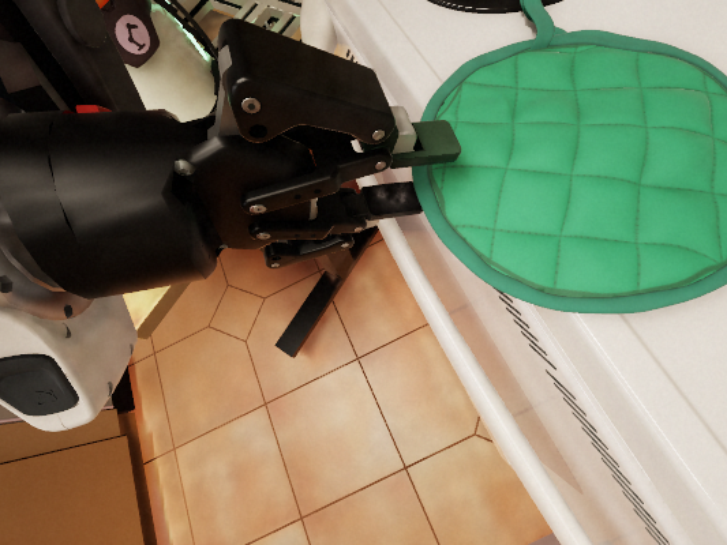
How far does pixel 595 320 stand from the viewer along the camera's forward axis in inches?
6.21

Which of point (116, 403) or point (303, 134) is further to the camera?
point (116, 403)

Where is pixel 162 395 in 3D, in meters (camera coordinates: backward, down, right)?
(-1.152, 0.456, -0.739)

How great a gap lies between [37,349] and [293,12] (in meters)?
0.55

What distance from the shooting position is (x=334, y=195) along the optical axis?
0.598 ft

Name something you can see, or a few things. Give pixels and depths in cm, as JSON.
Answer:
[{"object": "green round pot holder", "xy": [649, 181], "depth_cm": 16.7}]

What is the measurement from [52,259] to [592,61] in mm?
299

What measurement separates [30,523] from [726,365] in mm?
1200

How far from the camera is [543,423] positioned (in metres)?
0.31

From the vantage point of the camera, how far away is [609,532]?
273mm

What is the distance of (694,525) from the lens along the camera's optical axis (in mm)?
145

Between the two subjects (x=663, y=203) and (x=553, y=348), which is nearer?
(x=663, y=203)

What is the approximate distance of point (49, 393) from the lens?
122mm

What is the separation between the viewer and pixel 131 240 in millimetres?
109

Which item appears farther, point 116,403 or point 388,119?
point 116,403

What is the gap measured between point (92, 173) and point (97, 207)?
0.036ft

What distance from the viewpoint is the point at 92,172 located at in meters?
0.10

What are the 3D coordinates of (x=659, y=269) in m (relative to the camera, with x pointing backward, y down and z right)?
(-0.151, -0.002, 0.145)
